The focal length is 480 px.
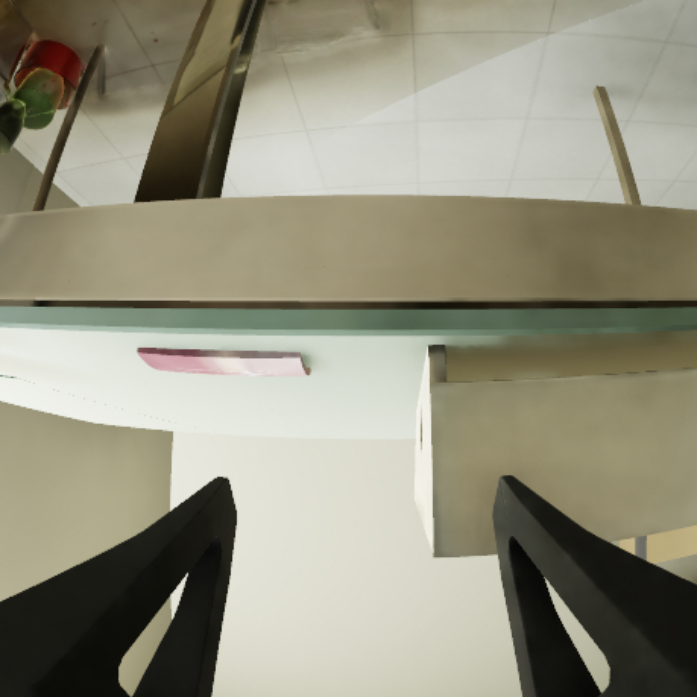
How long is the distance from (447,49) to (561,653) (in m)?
1.111

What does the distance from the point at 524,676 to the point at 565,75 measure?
121.6 centimetres

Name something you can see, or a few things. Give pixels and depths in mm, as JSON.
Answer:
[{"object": "pink rectangular slab", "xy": [225, 359], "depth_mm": 173}]

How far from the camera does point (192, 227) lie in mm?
162

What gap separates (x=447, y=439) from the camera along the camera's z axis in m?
0.145

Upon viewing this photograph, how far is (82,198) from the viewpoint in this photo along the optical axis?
154.1cm

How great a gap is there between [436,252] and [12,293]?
164 millimetres

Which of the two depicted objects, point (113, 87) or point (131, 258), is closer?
point (131, 258)

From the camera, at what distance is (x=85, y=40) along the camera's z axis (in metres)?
0.841

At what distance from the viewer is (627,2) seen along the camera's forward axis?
2.272 ft

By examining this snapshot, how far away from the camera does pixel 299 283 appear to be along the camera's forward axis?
0.155m

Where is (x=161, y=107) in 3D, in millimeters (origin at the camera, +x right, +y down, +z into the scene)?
(-505, -623, 1101)

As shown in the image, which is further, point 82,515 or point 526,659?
point 82,515

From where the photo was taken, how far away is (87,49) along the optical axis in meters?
0.869

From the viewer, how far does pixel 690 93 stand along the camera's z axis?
910 mm

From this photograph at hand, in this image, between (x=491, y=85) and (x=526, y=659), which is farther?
(x=491, y=85)

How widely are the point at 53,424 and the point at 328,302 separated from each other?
1701mm

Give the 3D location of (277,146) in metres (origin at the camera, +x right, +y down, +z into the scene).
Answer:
(-0.210, -0.573, 1.289)
